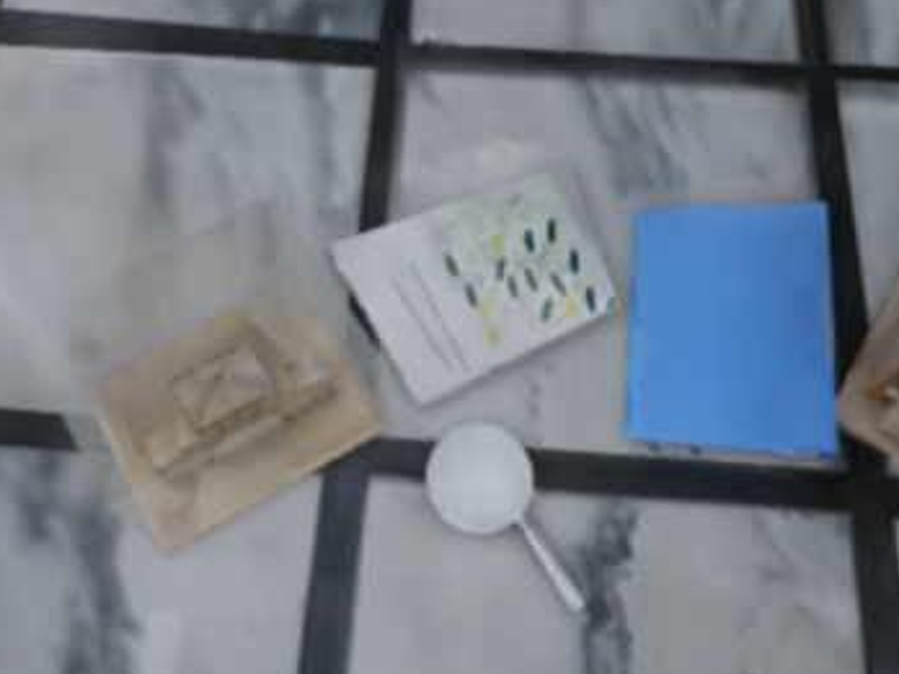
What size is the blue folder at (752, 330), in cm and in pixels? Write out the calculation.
Actual size ~ 23.1 cm
Opposite edges: (630, 330), (833, 330)
Apparent size = 833 - 630 = 203 px
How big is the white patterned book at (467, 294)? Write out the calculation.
Actual size ~ 29.0 cm
Opposite edges: (372, 327), (599, 249)
Apparent size = sqrt((599 - 372)**2 + (327 - 249)**2) = 240 px
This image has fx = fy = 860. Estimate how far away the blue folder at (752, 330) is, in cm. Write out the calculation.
Depth = focal length * actual size / apparent size = 860 * 23.1 / 203 = 97.9 cm
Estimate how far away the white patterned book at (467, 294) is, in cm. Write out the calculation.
Depth = focal length * actual size / apparent size = 860 * 29.0 / 240 = 103.9 cm
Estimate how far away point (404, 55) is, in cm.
118.6
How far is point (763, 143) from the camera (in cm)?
112.4
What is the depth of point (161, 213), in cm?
109.6
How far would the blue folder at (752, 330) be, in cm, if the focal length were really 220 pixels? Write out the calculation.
Depth = focal length * actual size / apparent size = 220 * 23.1 / 203 = 25.0 cm
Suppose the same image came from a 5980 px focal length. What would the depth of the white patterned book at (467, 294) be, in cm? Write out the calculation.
Depth = focal length * actual size / apparent size = 5980 * 29.0 / 240 = 722.6 cm
